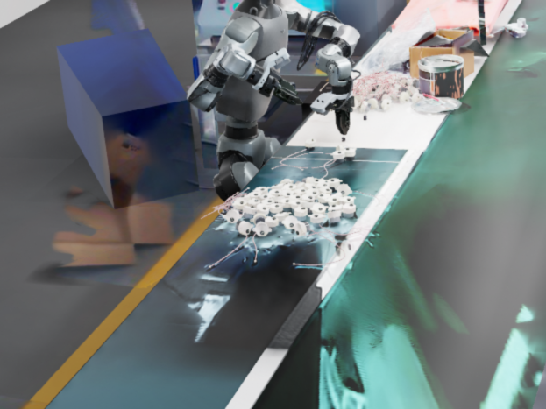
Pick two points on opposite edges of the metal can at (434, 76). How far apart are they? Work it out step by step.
Physical span ≈ 12.8 cm
Edges: (419, 76), (463, 76)
Span in the image = 463 − 419 = 44 px
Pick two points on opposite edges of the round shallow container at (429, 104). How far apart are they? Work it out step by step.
Physical span ≈ 14.3 cm
Edges: (411, 108), (461, 103)
Span in the image = √((461 − 411)² + (108 − 103)²) = 50 px
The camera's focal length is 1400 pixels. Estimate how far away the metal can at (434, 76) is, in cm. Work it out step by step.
Depth = focal length × physical span / span in the image = 1400 × 12.8 / 44 = 407.3 cm
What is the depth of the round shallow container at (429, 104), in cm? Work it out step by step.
Depth = focal length × physical span / span in the image = 1400 × 14.3 / 50 = 400.4 cm
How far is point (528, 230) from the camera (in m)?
3.137
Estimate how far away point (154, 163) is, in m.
5.433
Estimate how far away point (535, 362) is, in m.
2.576
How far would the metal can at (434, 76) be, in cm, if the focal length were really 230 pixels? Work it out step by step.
Depth = focal length × physical span / span in the image = 230 × 12.8 / 44 = 66.9 cm
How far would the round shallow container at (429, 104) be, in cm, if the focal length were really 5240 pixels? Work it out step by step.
Depth = focal length × physical span / span in the image = 5240 × 14.3 / 50 = 1498.6 cm
